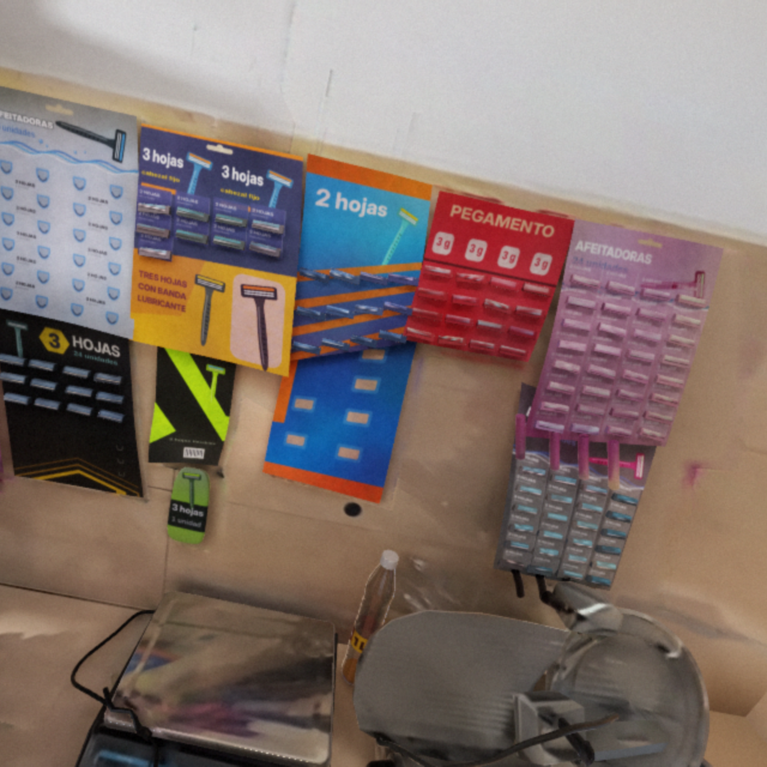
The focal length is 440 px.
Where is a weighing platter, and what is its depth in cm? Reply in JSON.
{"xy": [234, 705], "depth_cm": 67.2}
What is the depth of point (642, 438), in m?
0.678
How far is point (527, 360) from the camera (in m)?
0.673
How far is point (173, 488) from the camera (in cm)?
78.3
